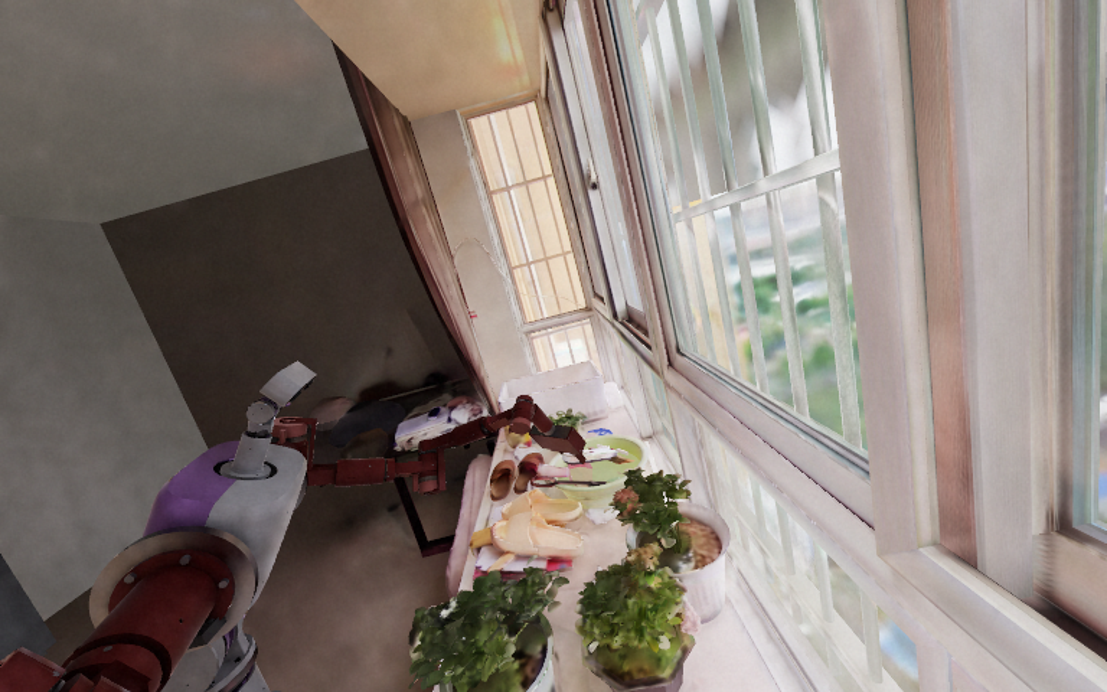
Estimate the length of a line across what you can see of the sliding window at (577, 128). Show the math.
True span ≈ 109.1 cm
Endpoints: (550, 10), (621, 318)
Span in the image = √((621 - 550)² + (318 - 10)²) = 316 px
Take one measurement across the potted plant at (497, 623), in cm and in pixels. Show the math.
True span ≈ 25.8 cm
Endpoints: (412, 623), (550, 623)
Span in the image = 550 - 412 = 138 px
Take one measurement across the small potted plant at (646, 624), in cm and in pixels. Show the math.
True span ≈ 22.7 cm
Endpoints: (583, 665), (687, 599)
Span in the image = √((687 - 583)² + (665 - 599)²) = 123 px
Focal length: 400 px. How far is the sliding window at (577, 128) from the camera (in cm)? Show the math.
Depth = focal length · true span / span in the image = 400 · 109.1 / 316 = 138.1 cm
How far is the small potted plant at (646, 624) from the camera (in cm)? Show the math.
Depth = focal length · true span / span in the image = 400 · 22.7 / 123 = 73.8 cm
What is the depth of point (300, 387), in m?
0.66
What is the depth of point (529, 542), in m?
1.13
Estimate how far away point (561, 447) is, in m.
1.23
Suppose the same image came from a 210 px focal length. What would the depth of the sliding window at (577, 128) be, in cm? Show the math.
Depth = focal length · true span / span in the image = 210 · 109.1 / 316 = 72.5 cm
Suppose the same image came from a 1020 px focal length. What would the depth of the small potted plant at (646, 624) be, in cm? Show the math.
Depth = focal length · true span / span in the image = 1020 · 22.7 / 123 = 188.2 cm
